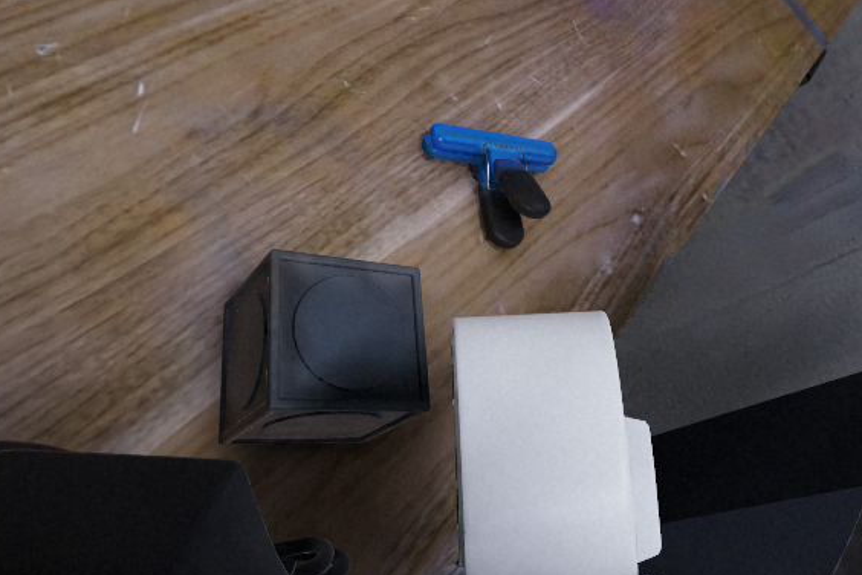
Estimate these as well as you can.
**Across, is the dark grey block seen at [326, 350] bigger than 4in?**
No

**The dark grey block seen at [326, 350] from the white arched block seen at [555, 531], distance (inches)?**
About 5in

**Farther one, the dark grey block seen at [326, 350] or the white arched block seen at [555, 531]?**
The dark grey block

